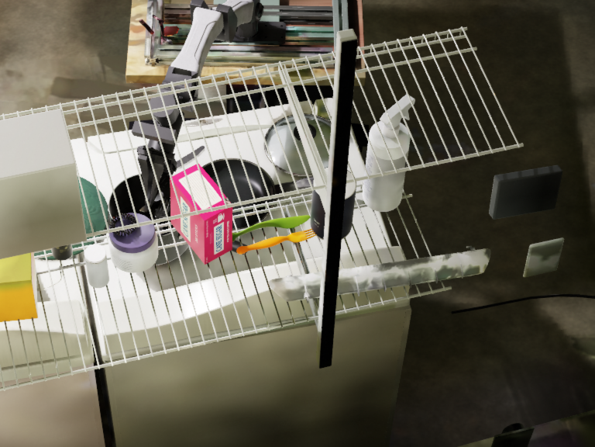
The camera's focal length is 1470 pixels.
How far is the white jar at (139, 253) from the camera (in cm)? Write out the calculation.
True size ≈ 9.1 cm
Edges: (110, 257), (157, 251)
Size in the image = √((157 − 110)² + (257 − 251)²) = 47 px
Distance = focal length × true size ÷ size in the image = 1470 × 9.1 ÷ 47 = 284.6 cm
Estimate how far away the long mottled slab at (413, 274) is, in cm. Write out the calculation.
True size ≈ 4.9 cm
Edges: (411, 259), (415, 283)
Size in the image = √((415 − 411)² + (283 − 259)²) = 24 px
Distance = focal length × true size ÷ size in the image = 1470 × 4.9 ÷ 24 = 300.1 cm
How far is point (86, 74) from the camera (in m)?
4.84
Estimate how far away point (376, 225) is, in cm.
333.7
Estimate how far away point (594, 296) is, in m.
4.34
